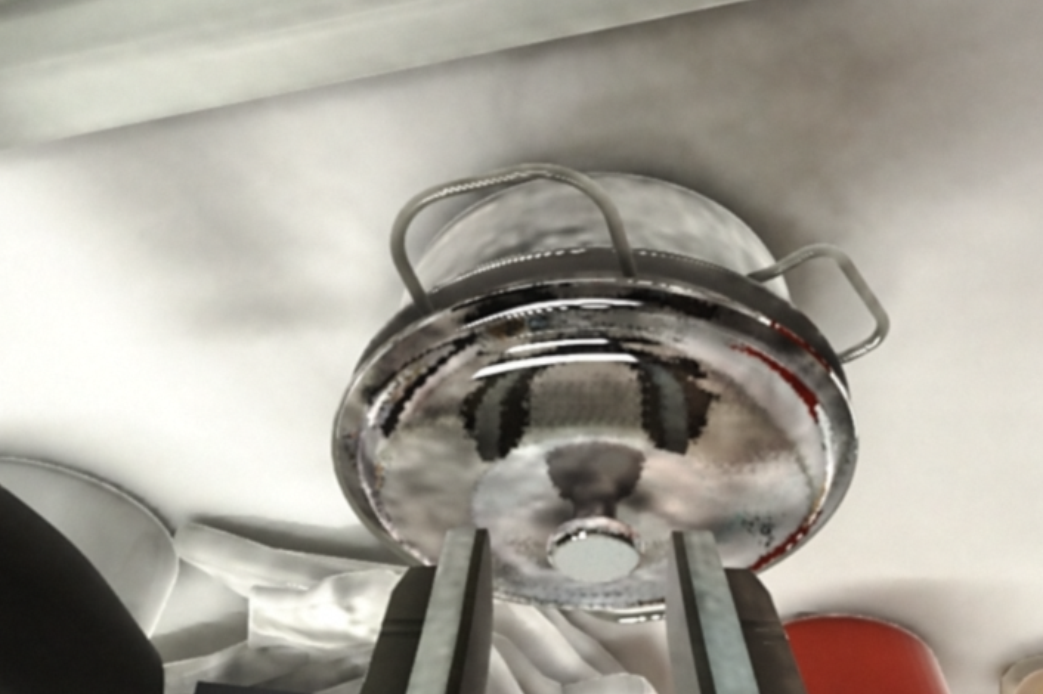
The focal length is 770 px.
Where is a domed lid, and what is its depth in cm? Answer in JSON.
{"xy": [641, 423], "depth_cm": 12.3}
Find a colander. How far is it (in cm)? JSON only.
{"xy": [396, 228], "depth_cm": 11.9}
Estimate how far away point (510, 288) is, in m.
0.118
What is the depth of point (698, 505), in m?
0.138
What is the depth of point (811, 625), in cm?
26.1
